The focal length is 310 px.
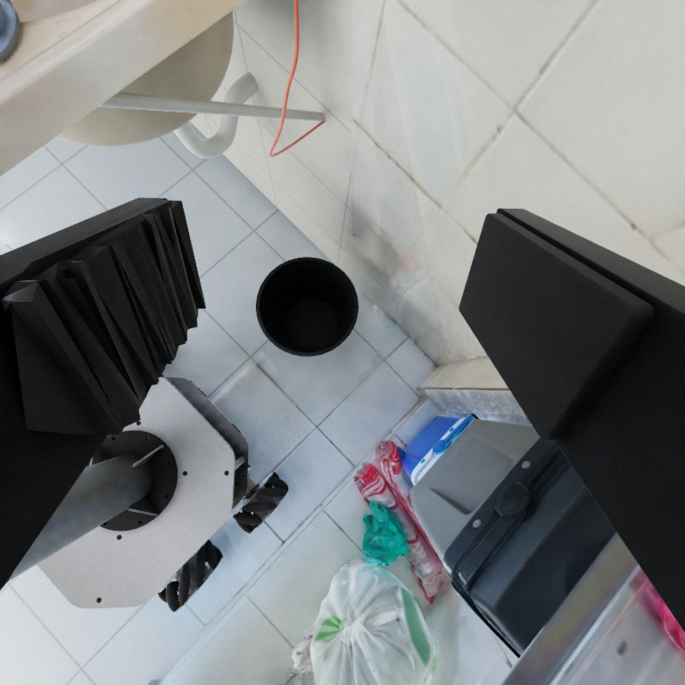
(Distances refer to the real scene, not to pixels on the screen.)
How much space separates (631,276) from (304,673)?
1395 millimetres

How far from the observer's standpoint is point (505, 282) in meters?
0.066

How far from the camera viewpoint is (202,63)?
17.21 inches

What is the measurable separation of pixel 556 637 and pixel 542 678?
0.098 ft

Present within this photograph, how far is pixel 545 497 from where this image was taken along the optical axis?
435 millimetres

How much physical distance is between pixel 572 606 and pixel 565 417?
0.330 m

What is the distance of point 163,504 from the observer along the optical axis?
0.809 meters

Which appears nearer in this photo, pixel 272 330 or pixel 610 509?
pixel 610 509

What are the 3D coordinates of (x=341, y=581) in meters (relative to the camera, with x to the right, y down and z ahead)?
(-0.004, 0.735, 0.951)

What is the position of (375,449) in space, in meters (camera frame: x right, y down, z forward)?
(0.114, 0.376, 1.083)

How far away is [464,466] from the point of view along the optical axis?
0.658 meters

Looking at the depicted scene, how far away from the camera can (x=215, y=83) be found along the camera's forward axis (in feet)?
1.595

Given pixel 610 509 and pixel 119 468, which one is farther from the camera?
pixel 119 468

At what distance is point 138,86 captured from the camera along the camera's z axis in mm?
396

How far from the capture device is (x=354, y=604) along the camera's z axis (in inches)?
34.57

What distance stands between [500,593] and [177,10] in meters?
0.744

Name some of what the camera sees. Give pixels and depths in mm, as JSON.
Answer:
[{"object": "green crumpled bag", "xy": [385, 538], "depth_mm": 962}, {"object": "red-and-white packaging", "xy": [387, 497], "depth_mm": 1019}, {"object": "white tied bag", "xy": [360, 617], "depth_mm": 851}, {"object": "black bucket", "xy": [322, 315], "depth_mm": 1236}, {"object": "red cord", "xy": [278, 135], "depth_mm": 442}]

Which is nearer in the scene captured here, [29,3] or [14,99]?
[14,99]
